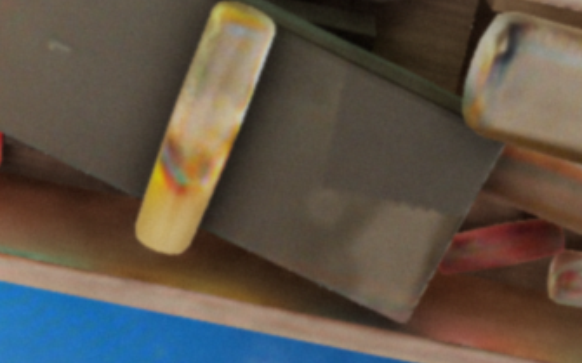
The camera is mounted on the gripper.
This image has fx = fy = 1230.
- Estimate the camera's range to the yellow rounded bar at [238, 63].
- 31.9cm
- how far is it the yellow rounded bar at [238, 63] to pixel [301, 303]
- 7.9cm
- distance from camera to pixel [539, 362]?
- 35.5cm
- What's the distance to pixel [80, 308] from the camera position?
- 44.5cm
